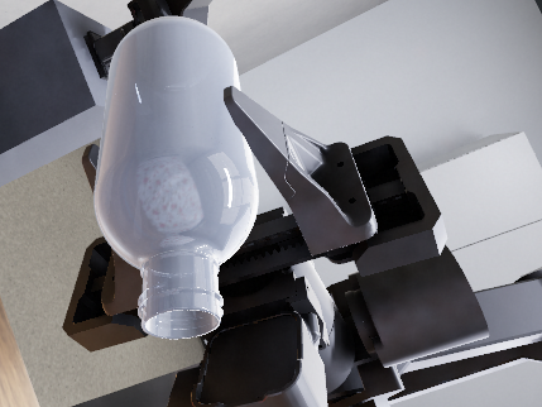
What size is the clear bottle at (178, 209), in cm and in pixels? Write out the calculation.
Actual size ≈ 12.9 cm
Edges: (145, 22), (200, 334)
Apparent size = √((200 − 145)² + (334 − 22)²) = 317 px
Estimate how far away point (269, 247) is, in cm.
23.6
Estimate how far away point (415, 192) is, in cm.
18.8
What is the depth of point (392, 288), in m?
0.25
